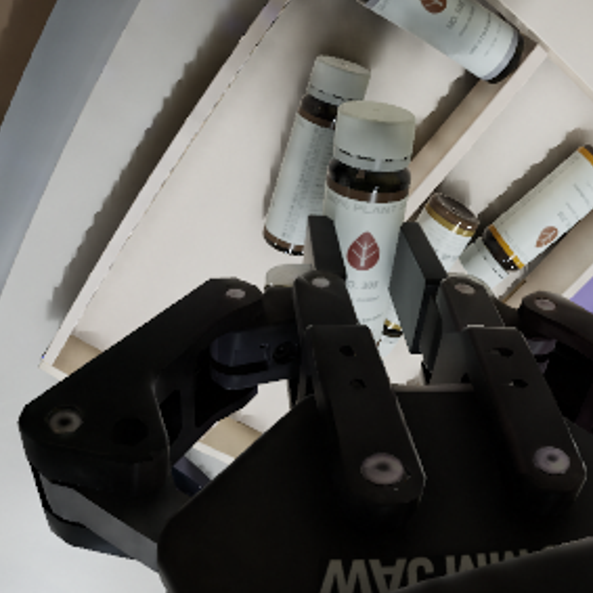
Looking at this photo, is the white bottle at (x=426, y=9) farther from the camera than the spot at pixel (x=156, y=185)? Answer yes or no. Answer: No
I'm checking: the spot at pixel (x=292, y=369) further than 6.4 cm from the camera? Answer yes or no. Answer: Yes
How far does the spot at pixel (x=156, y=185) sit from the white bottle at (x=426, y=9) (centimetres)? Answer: 12.0 cm
